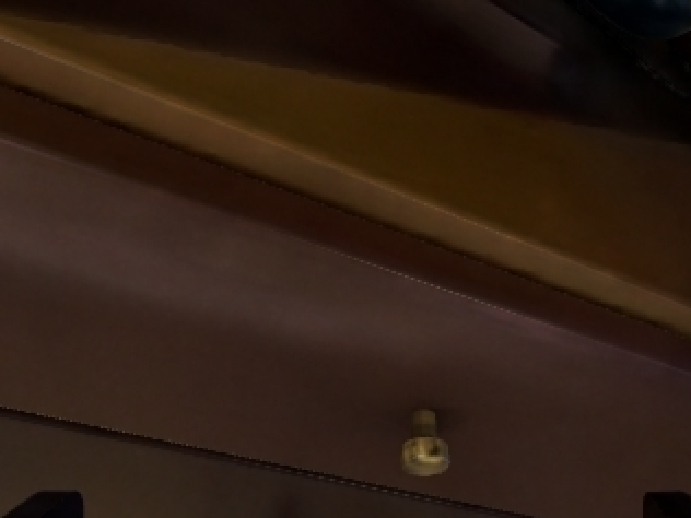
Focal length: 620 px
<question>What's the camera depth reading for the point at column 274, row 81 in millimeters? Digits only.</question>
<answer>167</answer>
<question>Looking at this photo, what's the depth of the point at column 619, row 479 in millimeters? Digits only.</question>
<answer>259</answer>
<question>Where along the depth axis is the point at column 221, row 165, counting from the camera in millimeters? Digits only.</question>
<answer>159</answer>
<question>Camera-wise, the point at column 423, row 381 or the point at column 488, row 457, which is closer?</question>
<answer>point at column 423, row 381</answer>
